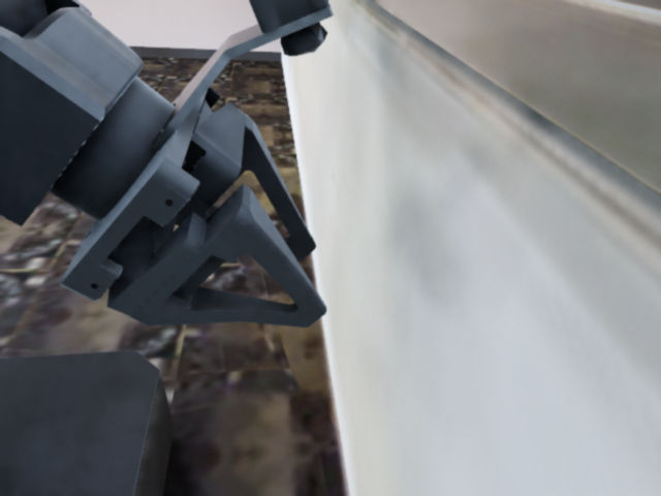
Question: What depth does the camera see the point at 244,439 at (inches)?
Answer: 42.9 inches

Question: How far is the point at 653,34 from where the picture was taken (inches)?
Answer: 6.6 inches

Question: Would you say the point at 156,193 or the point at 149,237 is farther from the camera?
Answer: the point at 149,237

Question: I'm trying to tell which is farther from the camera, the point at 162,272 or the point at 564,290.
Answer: the point at 564,290

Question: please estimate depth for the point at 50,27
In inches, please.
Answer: 5.5 inches

